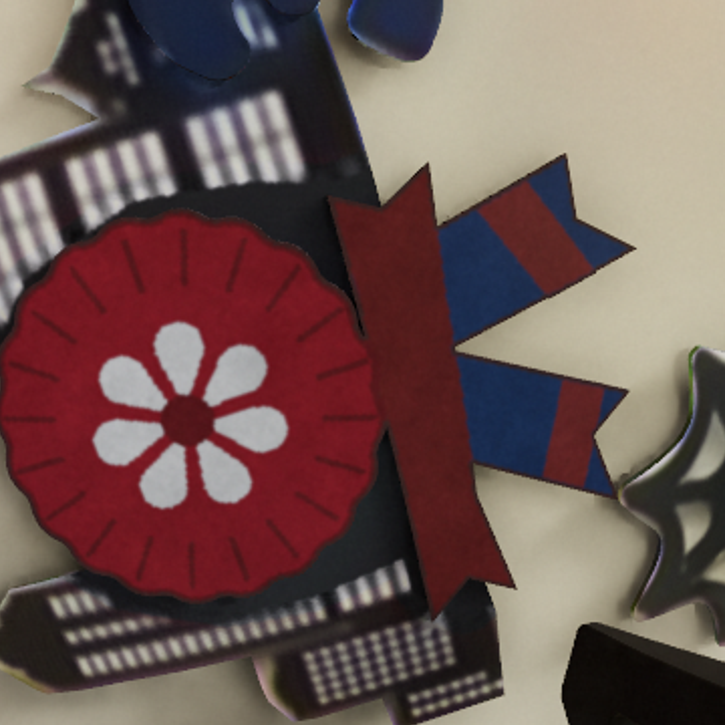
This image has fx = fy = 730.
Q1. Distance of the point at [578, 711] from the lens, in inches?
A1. Roughly 3.8 in from the viewpoint.

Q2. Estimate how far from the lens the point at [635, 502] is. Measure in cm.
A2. Its depth is about 11.2 cm.

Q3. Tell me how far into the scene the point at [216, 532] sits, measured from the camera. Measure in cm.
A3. Maybe 10.0 cm.

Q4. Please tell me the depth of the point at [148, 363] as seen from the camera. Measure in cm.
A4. It's 9.4 cm away.

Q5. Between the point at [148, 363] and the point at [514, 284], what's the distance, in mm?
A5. Roughly 51 mm.

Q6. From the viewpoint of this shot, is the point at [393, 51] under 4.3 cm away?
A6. no

